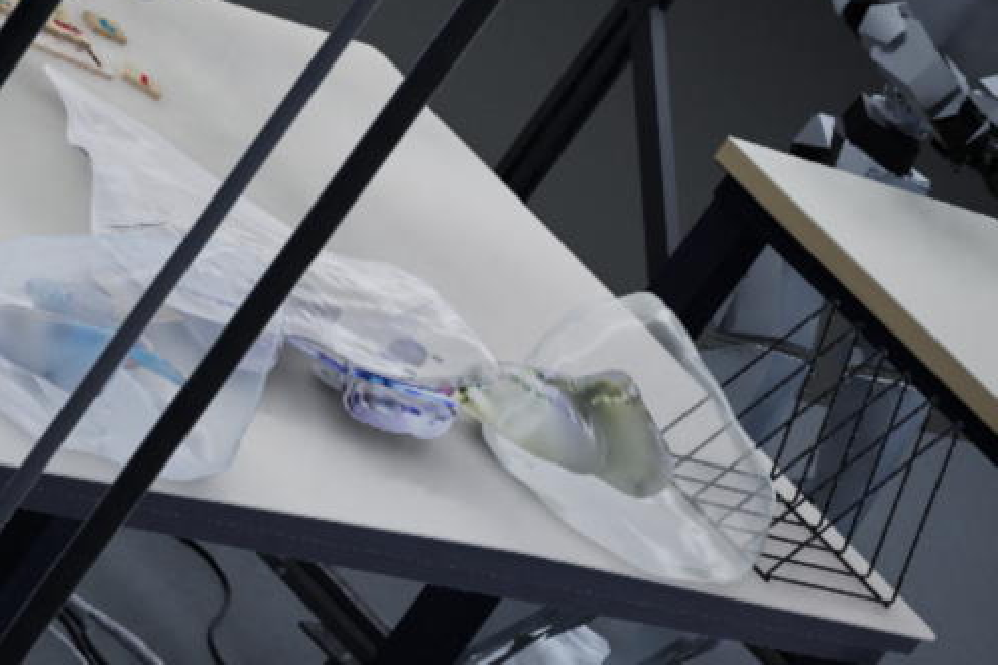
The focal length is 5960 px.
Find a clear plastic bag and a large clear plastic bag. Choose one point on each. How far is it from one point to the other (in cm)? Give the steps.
Clear plastic bag: pixel (678, 466), depth: about 436.1 cm
Large clear plastic bag: pixel (376, 353), depth: about 422.4 cm
Gap across the image: about 24.2 cm
Depth gap = 436.1 - 422.4 = 13.7 cm
Straight-line distance = sqrt(gap across the image^2 + depth gap^2) = sqrt(24.2^2 + 13.7^2) = 27.8 cm
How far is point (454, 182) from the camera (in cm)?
494.3
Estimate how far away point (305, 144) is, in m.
4.773
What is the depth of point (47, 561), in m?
5.229
